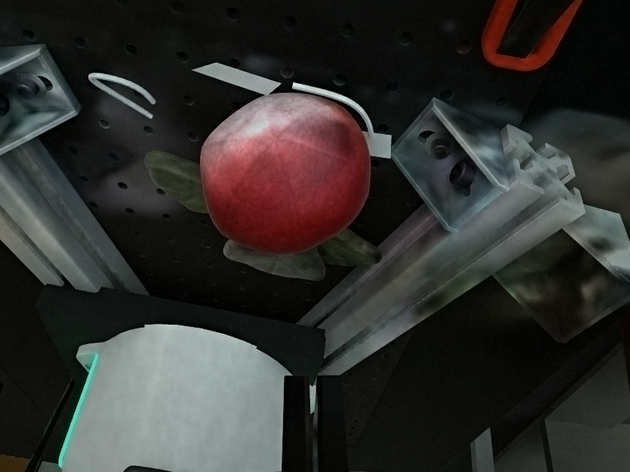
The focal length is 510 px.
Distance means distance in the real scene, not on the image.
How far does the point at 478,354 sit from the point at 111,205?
33.1 cm

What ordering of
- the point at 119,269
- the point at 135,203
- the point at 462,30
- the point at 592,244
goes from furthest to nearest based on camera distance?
the point at 119,269, the point at 135,203, the point at 592,244, the point at 462,30

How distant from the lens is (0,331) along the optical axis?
0.564 m

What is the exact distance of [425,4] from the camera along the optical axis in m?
0.206

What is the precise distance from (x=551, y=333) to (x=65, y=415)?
2.503 ft

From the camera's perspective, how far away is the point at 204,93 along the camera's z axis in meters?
0.254

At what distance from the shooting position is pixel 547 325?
27.1 cm

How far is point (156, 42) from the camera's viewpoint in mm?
234

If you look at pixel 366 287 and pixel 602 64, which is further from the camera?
pixel 366 287

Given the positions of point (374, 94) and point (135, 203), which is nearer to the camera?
point (374, 94)

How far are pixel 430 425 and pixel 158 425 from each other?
15.58 inches

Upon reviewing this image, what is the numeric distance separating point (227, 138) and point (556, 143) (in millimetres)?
173

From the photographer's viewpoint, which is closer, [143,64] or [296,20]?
[296,20]

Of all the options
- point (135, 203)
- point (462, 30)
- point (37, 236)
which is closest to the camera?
point (462, 30)

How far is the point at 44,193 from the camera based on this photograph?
312 mm

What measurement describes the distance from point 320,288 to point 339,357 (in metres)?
0.053

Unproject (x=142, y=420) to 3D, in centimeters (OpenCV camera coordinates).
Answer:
(-10.5, 11.2, 31.2)

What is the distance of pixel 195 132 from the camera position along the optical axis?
27.6 cm

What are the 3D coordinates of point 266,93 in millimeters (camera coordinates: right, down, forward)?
(-20, -58, 207)

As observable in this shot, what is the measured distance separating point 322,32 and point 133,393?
245 mm

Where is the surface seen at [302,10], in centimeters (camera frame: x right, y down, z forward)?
(-0.5, -9.6, 21.3)

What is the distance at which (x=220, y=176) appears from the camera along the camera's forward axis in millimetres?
205

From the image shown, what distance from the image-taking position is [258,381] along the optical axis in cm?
34.5
